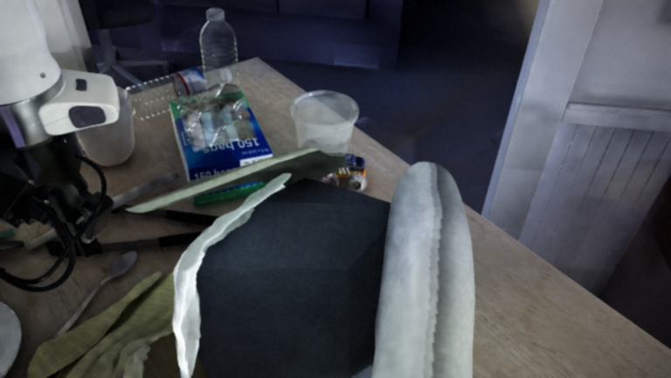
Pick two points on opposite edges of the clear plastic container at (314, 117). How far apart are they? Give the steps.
Physical span ≈ 10.4 cm
Opposite edges: (291, 115), (353, 125)
Span in the image = √((353 - 291)² + (125 - 115)²) = 63 px
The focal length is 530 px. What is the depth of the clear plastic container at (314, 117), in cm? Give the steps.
Depth = focal length × physical span / span in the image = 530 × 10.4 / 63 = 87.5 cm
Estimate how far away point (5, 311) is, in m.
0.64
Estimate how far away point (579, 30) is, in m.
1.01
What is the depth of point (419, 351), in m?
0.34
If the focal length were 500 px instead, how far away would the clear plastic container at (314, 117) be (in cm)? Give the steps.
Depth = focal length × physical span / span in the image = 500 × 10.4 / 63 = 82.5 cm
